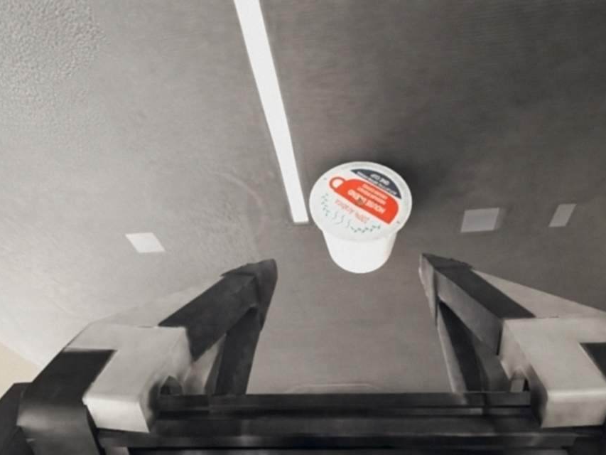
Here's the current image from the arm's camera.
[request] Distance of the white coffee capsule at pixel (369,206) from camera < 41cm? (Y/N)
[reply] Y
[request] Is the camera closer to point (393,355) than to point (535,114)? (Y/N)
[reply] N
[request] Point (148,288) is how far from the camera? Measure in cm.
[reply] ~31cm
